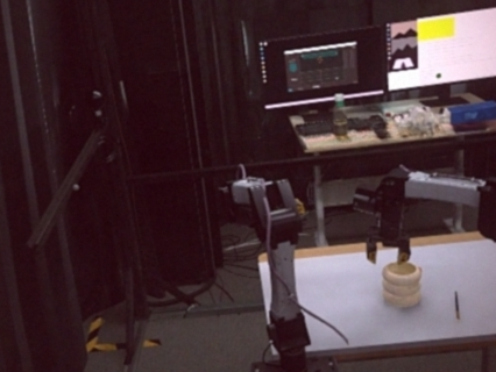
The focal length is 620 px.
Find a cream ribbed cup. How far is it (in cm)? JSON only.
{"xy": [403, 285], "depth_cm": 167.9}
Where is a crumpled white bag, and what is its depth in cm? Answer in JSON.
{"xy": [429, 119], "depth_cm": 288.5}
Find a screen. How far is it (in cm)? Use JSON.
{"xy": [461, 41], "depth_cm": 308.0}
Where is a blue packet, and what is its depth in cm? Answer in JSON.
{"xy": [470, 109], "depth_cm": 287.1}
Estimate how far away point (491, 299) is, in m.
1.70
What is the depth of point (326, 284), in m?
1.87
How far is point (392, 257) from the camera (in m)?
1.98
